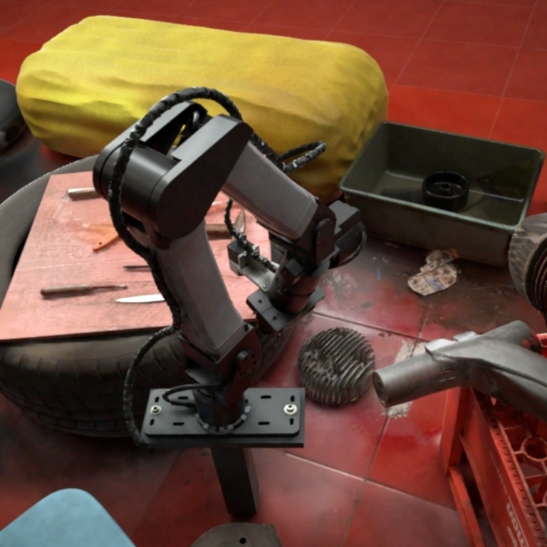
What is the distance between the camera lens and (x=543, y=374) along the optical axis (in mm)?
743

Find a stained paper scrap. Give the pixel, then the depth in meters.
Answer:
[431, 273], 1.323 meters

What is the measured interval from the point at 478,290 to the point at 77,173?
0.825 m

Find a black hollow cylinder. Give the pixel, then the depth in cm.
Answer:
[446, 193], 145.0 cm

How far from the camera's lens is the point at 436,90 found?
1.843 metres

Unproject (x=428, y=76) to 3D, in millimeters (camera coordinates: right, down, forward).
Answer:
(448, -570, 1901)

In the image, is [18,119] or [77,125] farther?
[18,119]

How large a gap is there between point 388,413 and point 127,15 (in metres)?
1.935

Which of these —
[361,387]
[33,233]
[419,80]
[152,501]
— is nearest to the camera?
[152,501]

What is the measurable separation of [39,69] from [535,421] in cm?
137.8

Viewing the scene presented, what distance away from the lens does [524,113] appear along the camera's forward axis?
1715 mm

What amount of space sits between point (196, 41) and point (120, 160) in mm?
1173

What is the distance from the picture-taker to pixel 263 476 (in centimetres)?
104.2

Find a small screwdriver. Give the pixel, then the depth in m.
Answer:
(43, 291), 1.050 m

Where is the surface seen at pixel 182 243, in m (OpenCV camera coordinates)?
(-0.084, -0.028, 0.608)

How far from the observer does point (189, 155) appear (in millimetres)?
558

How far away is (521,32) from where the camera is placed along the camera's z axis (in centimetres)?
204.3

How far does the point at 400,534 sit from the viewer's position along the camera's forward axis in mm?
955

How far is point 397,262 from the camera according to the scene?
136.2cm

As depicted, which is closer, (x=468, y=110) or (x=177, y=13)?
(x=468, y=110)
